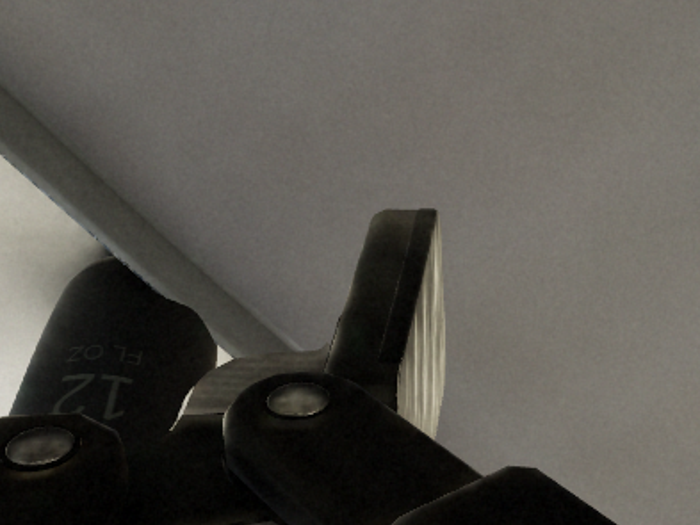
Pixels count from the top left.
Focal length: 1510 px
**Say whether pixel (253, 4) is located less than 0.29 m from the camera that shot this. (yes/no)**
no

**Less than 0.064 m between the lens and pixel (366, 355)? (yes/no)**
no

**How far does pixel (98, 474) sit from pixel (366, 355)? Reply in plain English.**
Pixel (98, 474) lies at a distance from pixel (366, 355) of about 0.027 m.

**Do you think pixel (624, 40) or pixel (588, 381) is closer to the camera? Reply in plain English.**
Between pixel (624, 40) and pixel (588, 381), the one closer to the camera is pixel (624, 40).

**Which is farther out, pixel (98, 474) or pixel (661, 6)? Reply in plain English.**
As for pixel (98, 474) and pixel (661, 6), the farther away is pixel (661, 6).

